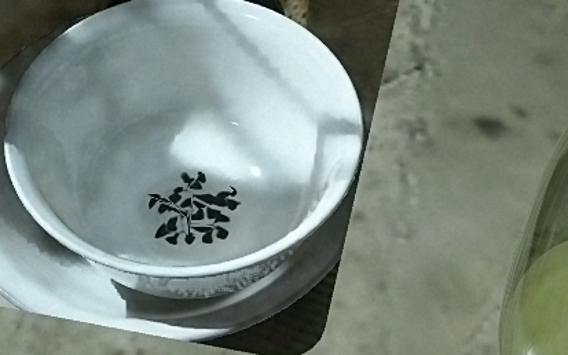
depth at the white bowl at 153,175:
62.8 centimetres.
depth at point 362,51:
68.5 centimetres.
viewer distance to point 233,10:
60.8 centimetres.
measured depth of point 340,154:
56.7 centimetres.
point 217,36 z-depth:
61.5 centimetres.
